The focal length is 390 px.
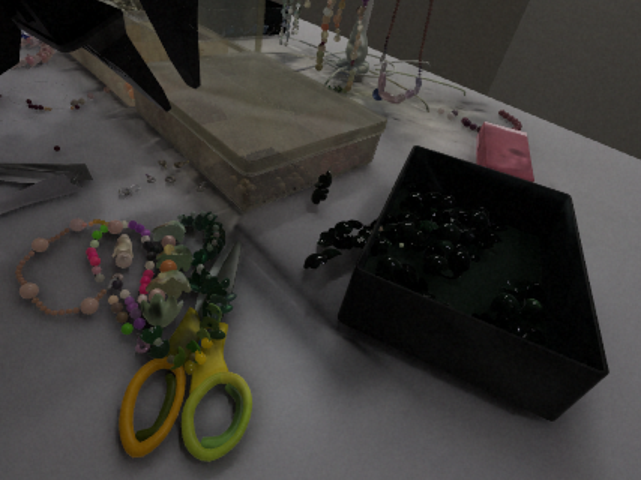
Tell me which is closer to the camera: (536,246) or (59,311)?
(59,311)

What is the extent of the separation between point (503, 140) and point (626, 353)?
0.204 m

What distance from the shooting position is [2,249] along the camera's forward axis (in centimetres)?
19.1

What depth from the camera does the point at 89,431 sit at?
14.1cm

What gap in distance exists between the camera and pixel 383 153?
34.2 centimetres

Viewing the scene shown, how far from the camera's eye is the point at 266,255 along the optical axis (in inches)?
8.80

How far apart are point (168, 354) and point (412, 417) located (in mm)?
105

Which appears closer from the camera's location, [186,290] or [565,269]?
[186,290]

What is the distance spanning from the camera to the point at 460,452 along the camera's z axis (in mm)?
164

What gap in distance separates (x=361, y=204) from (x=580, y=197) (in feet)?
0.651

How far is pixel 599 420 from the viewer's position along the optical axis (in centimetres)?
18.7

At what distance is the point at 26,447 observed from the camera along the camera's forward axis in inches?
5.23

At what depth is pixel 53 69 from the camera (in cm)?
36.0

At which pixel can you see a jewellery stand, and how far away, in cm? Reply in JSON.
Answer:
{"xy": [358, 38], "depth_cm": 38.4}

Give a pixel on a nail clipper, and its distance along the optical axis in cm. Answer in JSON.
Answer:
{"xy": [44, 179], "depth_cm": 23.0}

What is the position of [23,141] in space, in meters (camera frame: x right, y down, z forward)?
(-0.217, -0.072, 0.263)

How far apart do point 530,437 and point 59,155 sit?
31.8cm

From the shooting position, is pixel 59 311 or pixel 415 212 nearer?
pixel 59 311

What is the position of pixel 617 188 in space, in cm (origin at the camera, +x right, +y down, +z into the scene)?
(26.3, -4.8, 36.6)
